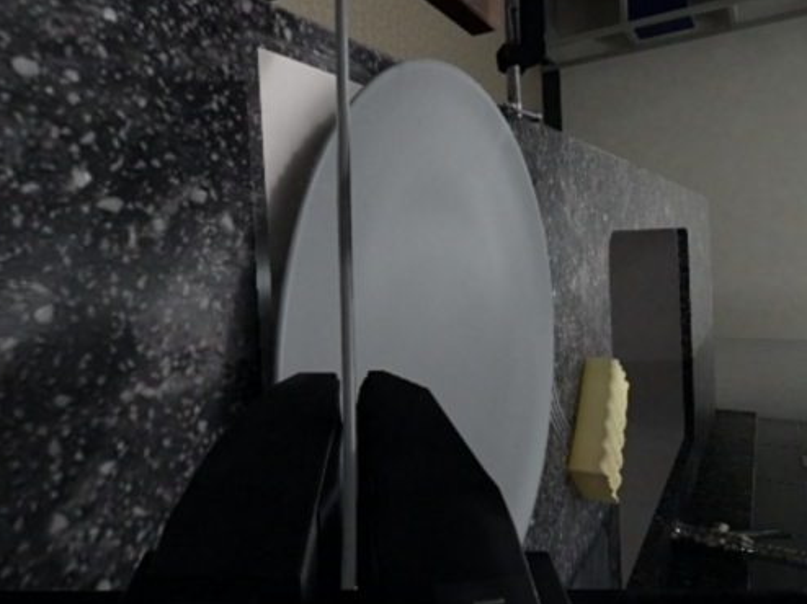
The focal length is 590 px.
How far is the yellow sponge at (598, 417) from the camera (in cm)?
49.0
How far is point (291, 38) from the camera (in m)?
0.211
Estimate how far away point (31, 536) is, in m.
0.133
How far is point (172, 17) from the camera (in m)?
0.169
